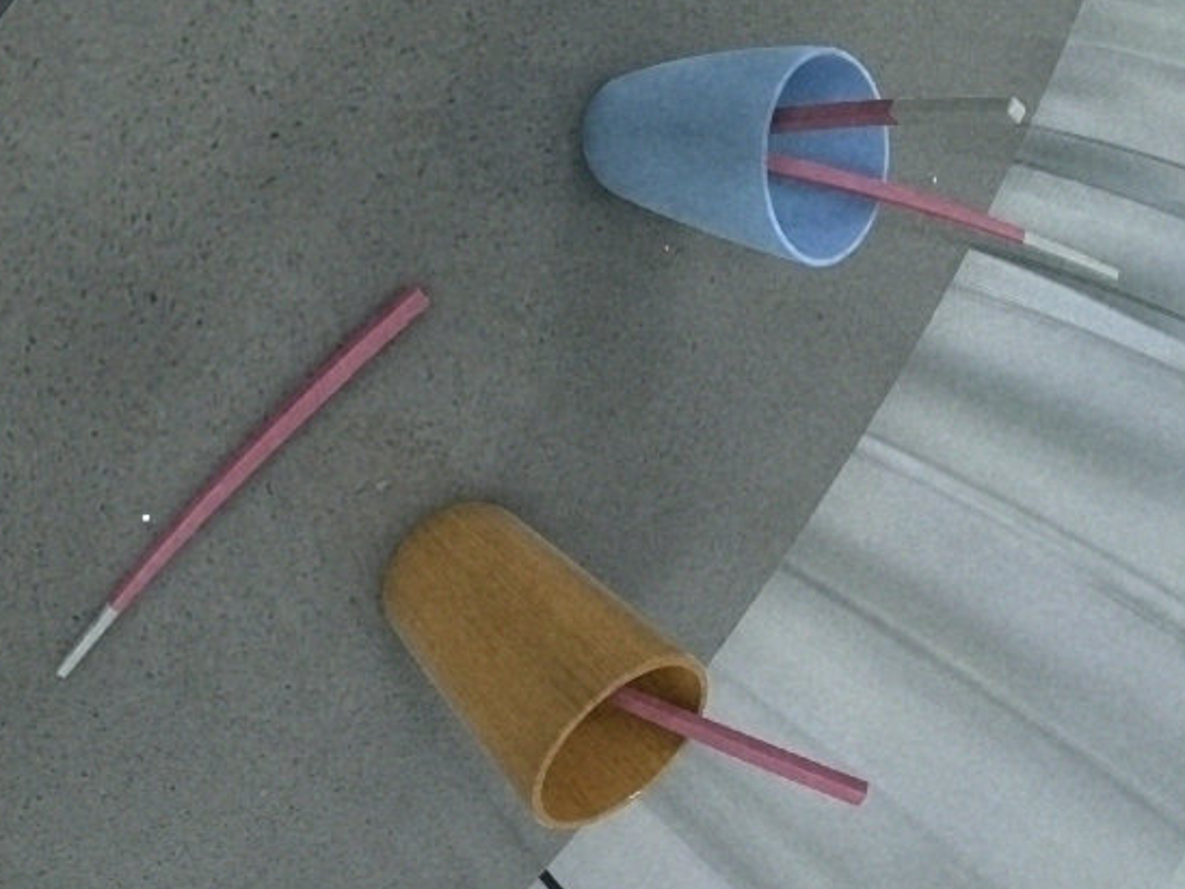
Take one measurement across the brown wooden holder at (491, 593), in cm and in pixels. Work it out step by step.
Actual size ≈ 14.8 cm
Edges: (411, 533), (657, 779)
Size in the image = √((657 - 411)² + (779 - 533)²) = 348 px
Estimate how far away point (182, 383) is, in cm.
22.3
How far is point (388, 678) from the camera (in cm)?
34.6
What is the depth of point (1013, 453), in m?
0.443
